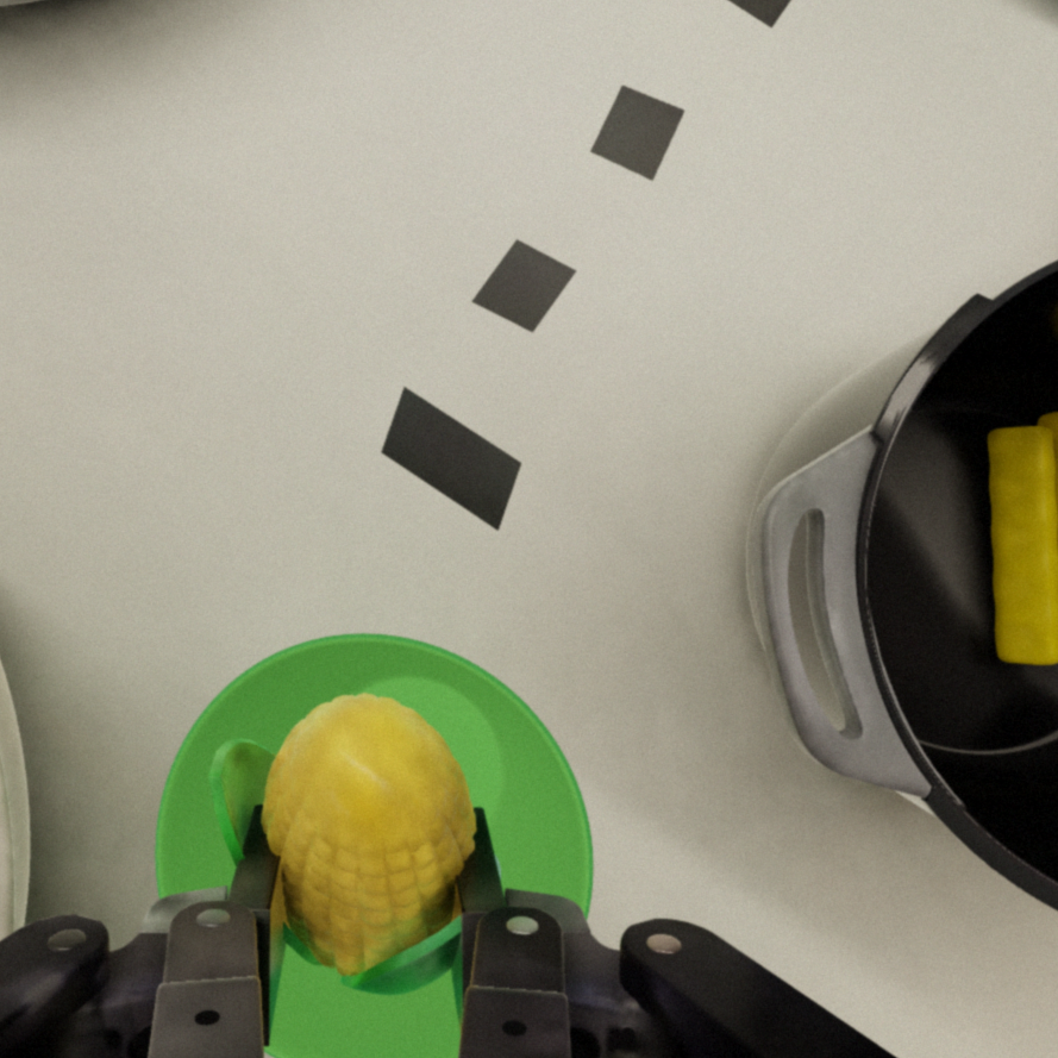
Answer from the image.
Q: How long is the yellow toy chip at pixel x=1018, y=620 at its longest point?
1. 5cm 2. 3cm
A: 1. 5cm
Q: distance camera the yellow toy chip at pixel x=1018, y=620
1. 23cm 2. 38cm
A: 1. 23cm
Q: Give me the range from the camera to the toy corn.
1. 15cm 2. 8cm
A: 1. 15cm
